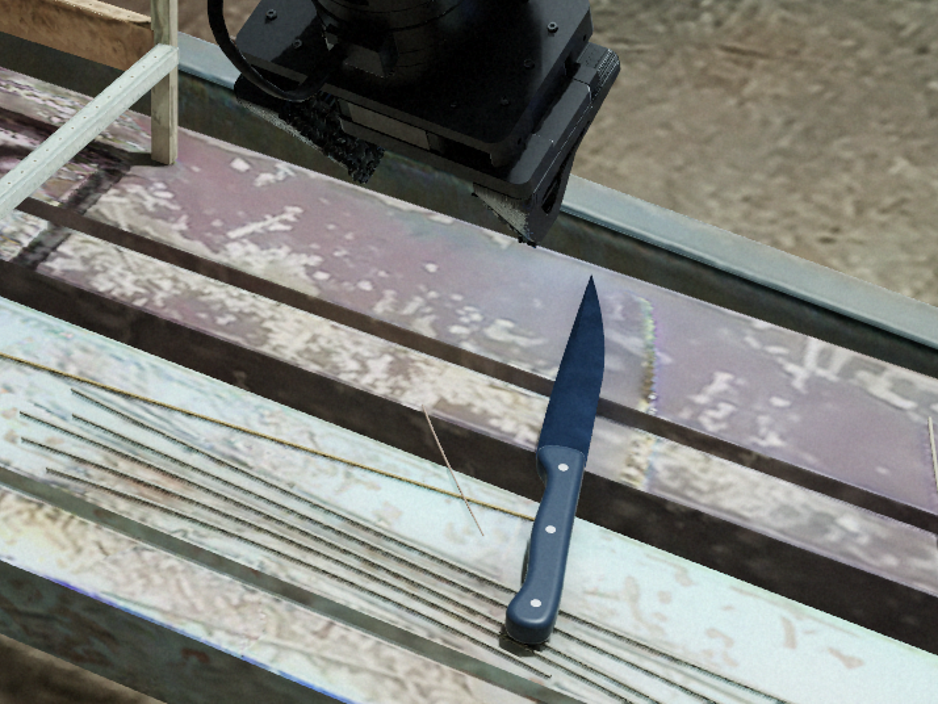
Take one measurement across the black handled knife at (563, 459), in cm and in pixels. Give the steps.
Real span: about 2.2 cm
Opposite edges: (536, 454), (585, 464)
Span in pixels = sqrt((585 - 536)^2 + (464 - 454)^2) = 50 px
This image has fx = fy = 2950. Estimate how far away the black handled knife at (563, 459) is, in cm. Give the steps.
Depth = focal length * real span / span in pixels = 2950 * 2.2 / 50 = 129.8 cm
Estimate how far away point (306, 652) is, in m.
1.185
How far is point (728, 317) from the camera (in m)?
1.358
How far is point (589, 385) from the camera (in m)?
1.306
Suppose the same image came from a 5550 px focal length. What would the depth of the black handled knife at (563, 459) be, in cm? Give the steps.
Depth = focal length * real span / span in pixels = 5550 * 2.2 / 50 = 244.2 cm
